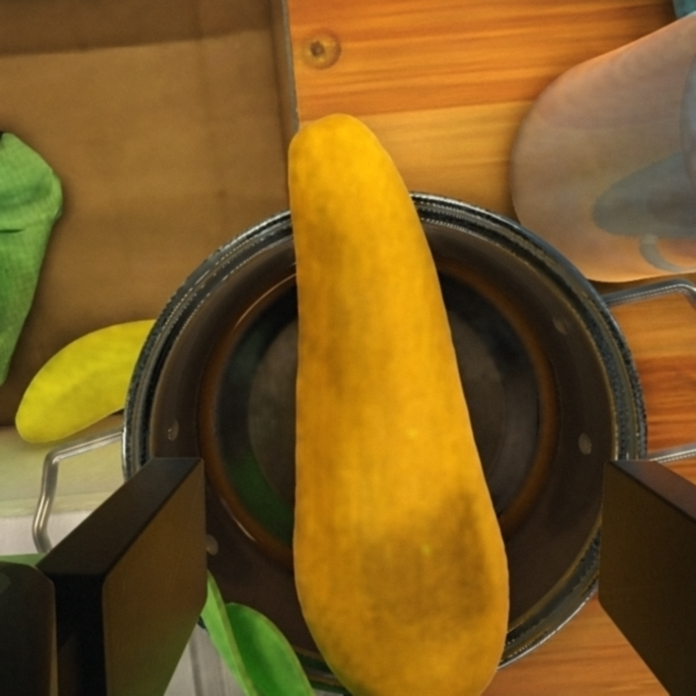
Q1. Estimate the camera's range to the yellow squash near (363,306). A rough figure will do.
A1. approximately 10 cm

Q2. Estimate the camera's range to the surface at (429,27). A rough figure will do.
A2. approximately 14 cm

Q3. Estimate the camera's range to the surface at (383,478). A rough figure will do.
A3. approximately 10 cm

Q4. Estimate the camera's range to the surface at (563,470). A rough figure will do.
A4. approximately 15 cm

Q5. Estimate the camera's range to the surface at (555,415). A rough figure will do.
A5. approximately 15 cm

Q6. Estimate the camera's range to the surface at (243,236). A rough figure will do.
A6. approximately 12 cm

